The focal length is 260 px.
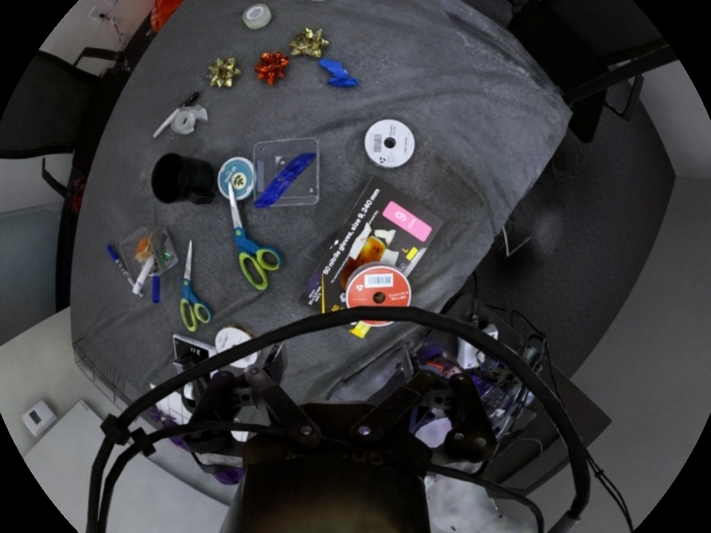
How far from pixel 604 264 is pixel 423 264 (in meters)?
1.665

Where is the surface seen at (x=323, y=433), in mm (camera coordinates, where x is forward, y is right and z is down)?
(101, -14, 74)

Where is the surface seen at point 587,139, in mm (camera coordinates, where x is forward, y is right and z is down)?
(625, 849, -467)

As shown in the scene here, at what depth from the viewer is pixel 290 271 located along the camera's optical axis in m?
0.480

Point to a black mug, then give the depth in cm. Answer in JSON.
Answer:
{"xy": [192, 184], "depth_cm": 35.5}

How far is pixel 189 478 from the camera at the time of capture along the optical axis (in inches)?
22.70

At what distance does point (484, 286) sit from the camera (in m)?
1.235

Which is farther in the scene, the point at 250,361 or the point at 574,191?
the point at 574,191

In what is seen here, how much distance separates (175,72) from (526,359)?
3.453 feet

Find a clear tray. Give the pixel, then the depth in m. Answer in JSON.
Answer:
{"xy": [160, 251], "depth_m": 0.413}

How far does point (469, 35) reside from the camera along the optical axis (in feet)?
1.147

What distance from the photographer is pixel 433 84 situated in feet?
1.265

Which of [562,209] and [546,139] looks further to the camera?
[562,209]

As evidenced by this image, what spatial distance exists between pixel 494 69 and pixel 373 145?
30.9cm

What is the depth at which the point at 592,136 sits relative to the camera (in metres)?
0.607

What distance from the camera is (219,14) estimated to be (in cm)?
33.3

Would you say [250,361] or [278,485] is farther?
[250,361]

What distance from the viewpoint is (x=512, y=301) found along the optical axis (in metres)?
1.256

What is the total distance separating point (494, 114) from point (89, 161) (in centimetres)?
142.1

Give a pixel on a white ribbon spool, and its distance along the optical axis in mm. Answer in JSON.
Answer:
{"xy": [395, 130], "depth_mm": 394}
